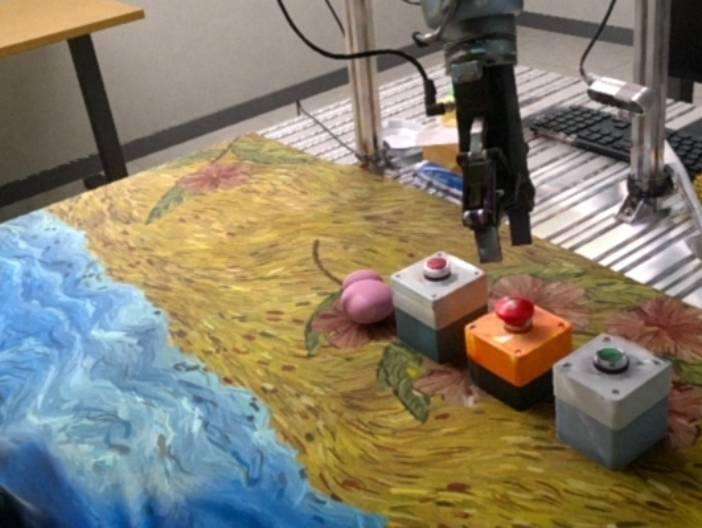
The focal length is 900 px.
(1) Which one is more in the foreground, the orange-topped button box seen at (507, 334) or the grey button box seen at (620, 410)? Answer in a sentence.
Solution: Comparing how far the orange-topped button box seen at (507, 334) and the grey button box seen at (620, 410) are from the camera, the nearer is the grey button box.
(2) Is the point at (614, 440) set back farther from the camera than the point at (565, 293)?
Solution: No
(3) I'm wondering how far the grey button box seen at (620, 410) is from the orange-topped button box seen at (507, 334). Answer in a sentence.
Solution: The distance from the orange-topped button box seen at (507, 334) to the grey button box seen at (620, 410) is 150 mm.
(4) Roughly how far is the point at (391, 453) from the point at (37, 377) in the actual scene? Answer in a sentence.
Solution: From the point at (391, 453) to the point at (37, 377) it is 431 mm.
